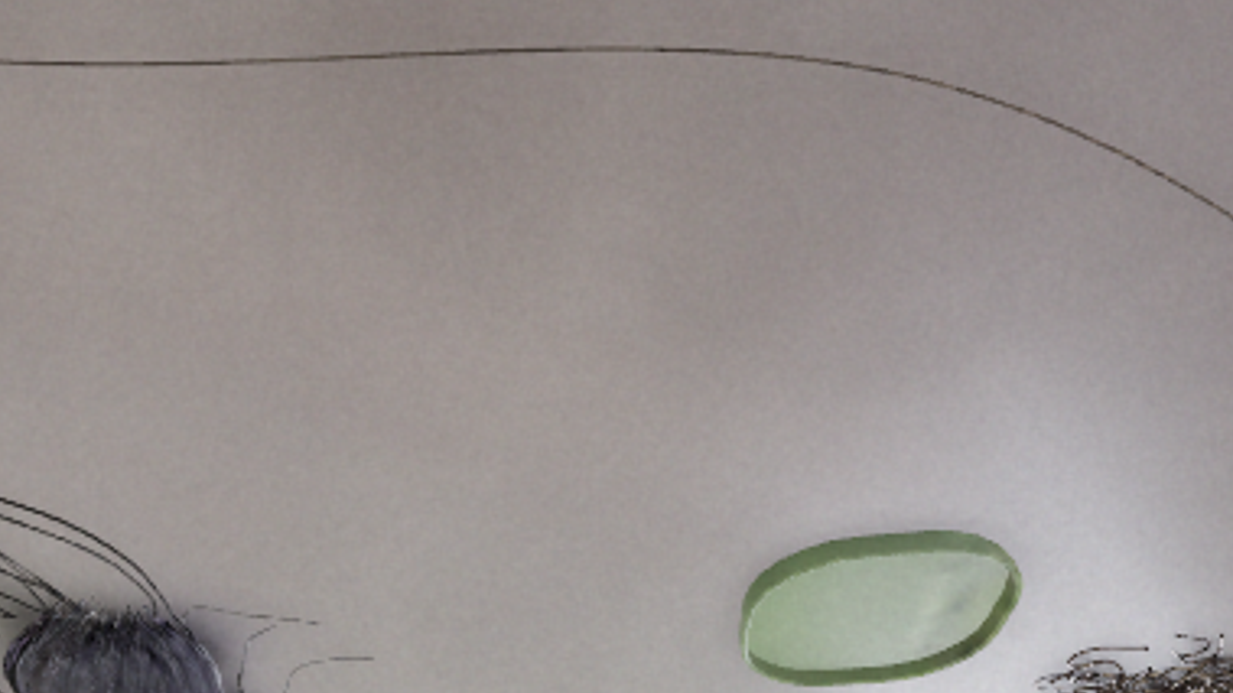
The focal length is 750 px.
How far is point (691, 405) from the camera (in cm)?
14.8
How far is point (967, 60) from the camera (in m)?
0.101
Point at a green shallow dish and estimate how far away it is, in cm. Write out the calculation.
Location: (935, 574)
Edge pixels: (738, 619), (1021, 597)
Size in the image = √((1021 - 738)² + (619 - 597)²) = 284 px
Actual size ≈ 6.8 cm
Distance from the camera = focal length × actual size / size in the image = 750 × 6.8 / 284 = 18.0 cm
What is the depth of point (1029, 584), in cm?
19.2
